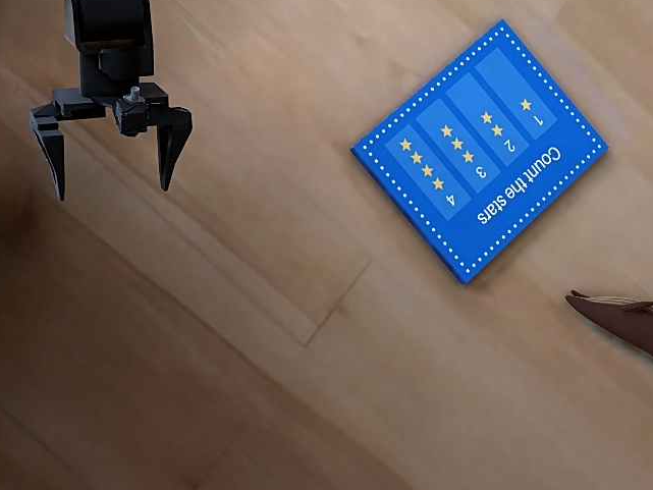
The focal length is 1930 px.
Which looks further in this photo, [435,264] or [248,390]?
[435,264]

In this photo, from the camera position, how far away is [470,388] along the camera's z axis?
2369 millimetres

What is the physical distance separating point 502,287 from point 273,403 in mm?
358

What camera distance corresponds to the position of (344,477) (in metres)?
2.267

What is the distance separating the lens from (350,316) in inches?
91.73

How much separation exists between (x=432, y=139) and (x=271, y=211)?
0.245m

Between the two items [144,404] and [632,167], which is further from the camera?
[632,167]

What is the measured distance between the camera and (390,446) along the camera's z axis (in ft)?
7.555

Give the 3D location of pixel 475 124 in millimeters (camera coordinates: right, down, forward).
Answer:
(190, -154, 2465)

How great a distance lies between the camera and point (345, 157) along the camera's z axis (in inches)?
94.07

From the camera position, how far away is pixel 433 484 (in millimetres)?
2312

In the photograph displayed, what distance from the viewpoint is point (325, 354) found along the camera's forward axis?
2.302 m

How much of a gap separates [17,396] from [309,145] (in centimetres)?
49.6

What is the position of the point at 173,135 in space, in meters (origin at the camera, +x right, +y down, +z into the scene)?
(-0.147, -0.105, 1.843)

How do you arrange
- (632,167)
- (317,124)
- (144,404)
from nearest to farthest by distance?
(144,404) < (317,124) < (632,167)

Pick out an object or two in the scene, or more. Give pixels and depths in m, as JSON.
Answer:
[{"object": "blue picture book", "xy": [434, 154], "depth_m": 2.428}, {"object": "brown toy whale", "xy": [647, 328], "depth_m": 2.458}]

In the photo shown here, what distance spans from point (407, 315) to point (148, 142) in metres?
0.383

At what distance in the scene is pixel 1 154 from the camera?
7.231 feet
